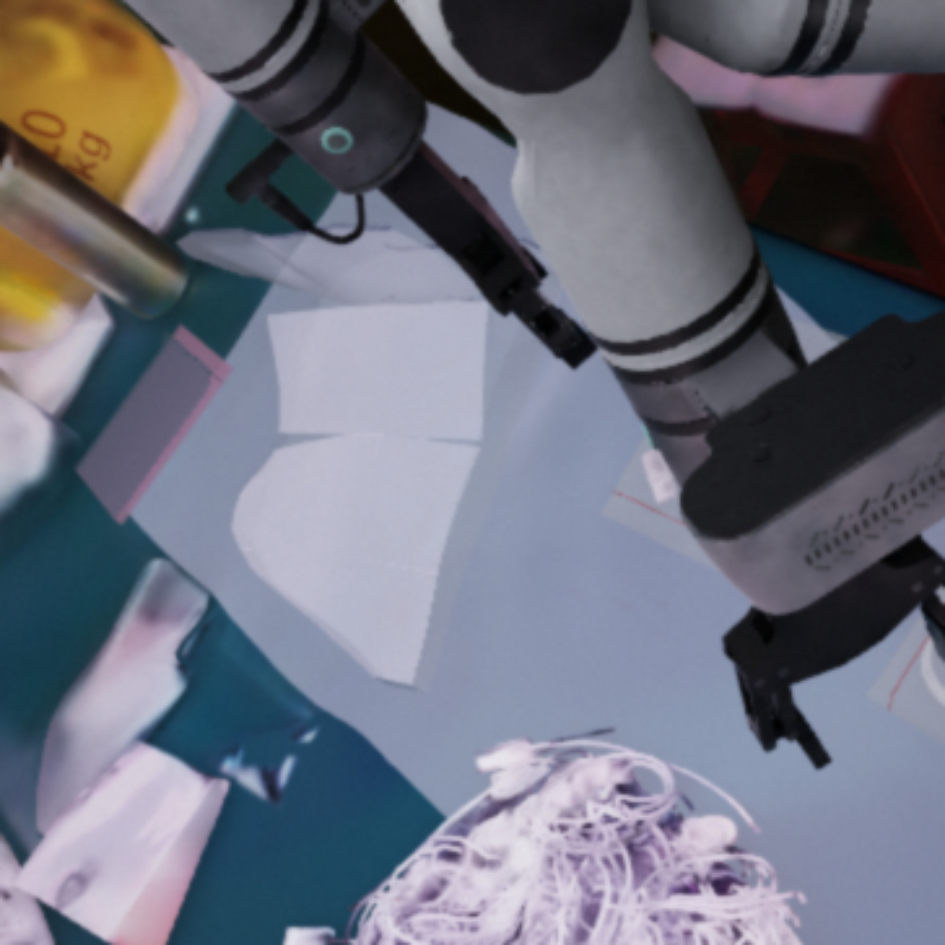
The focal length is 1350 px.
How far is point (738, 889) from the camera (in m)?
0.632
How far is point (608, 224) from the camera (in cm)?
36.4
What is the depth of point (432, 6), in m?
0.312
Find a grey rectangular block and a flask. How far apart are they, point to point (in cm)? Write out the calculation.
Grey rectangular block: at (118, 453), depth ≈ 108.4 cm
Flask: at (138, 260), depth ≈ 110.2 cm
Offset across the image ≈ 16.0 cm
Depth offset = 110.2 − 108.4 = 1.8 cm
Total distance = √(offset across the image² + depth offset²) = √(16.0² + 1.8²) = 16.1 cm
